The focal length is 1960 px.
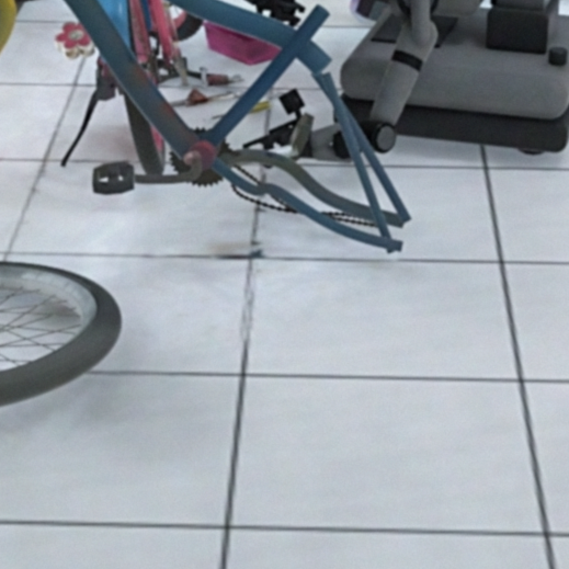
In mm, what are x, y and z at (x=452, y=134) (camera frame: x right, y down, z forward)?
(342, -306, 3984)

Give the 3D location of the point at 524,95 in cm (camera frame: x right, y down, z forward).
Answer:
(48.1, -37.7, 391.3)

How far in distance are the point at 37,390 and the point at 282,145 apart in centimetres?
101.3

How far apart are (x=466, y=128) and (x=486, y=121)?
0.04m

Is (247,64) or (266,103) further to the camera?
(247,64)

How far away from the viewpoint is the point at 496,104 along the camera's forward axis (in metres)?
3.94

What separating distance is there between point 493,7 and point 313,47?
2.389ft

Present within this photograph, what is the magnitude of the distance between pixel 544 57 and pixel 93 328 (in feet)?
4.39

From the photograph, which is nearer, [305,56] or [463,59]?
[305,56]

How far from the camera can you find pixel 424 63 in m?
3.99

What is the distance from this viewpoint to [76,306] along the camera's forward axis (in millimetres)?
3274

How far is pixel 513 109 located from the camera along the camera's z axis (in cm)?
393.5

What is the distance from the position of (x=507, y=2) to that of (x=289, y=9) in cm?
55.3

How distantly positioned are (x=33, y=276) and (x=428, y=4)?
0.99 metres

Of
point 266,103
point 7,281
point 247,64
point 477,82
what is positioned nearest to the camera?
point 7,281

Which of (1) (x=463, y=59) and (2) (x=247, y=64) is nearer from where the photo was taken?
(1) (x=463, y=59)

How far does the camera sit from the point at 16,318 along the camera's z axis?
10.763ft

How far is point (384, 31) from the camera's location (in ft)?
13.60

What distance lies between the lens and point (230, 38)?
4537mm

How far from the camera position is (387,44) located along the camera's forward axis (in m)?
4.09

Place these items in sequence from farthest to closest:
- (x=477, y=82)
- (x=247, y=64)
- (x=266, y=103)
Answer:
(x=247, y=64) > (x=266, y=103) > (x=477, y=82)

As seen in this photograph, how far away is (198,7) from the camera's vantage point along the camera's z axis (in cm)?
341.7

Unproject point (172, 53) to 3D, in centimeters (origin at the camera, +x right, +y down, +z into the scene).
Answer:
(-22.2, -45.9, 387.4)
